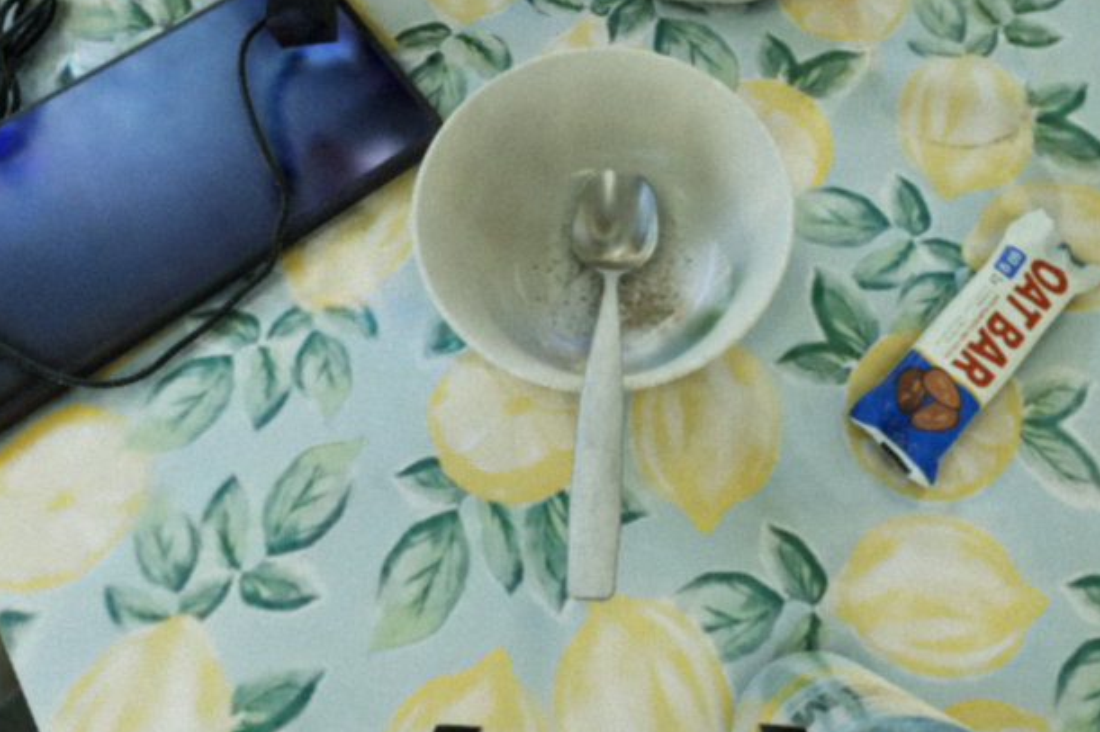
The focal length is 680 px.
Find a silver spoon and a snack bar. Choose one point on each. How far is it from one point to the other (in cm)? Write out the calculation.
Silver spoon: at (611, 214), depth: about 32.1 cm
Snack bar: at (985, 360), depth: about 29.4 cm
Offset across the image: about 17.6 cm
Depth offset = 32.1 - 29.4 = 2.7 cm
Distance = sqrt(offset across the image^2 + depth offset^2) = sqrt(17.6^2 + 2.7^2) = 17.8 cm
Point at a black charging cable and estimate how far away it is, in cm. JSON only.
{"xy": [290, 18], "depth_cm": 33.5}
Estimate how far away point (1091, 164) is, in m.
0.341
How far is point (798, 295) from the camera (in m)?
0.319
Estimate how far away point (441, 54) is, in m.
0.362
